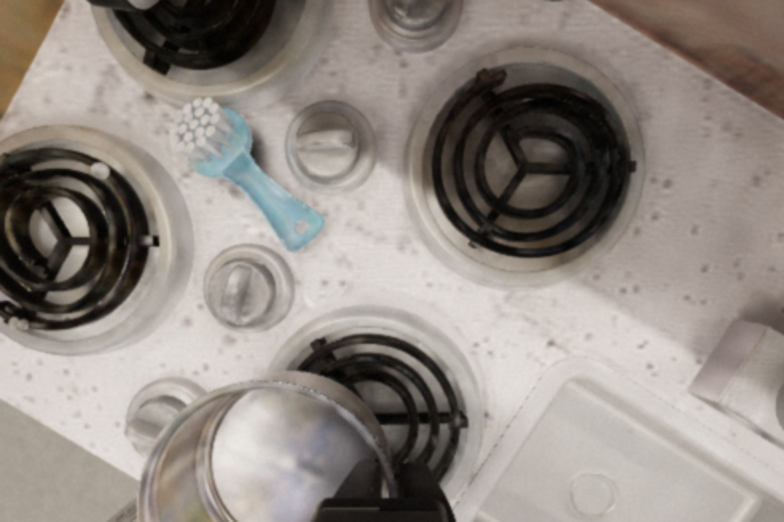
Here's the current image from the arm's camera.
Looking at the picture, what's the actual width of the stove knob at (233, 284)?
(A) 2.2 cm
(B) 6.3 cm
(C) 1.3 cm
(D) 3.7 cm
D
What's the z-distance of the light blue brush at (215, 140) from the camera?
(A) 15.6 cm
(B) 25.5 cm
A
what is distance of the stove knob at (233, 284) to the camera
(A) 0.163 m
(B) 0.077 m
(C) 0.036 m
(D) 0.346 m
A
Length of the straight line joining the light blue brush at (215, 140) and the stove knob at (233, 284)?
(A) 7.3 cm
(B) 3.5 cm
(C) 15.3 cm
A
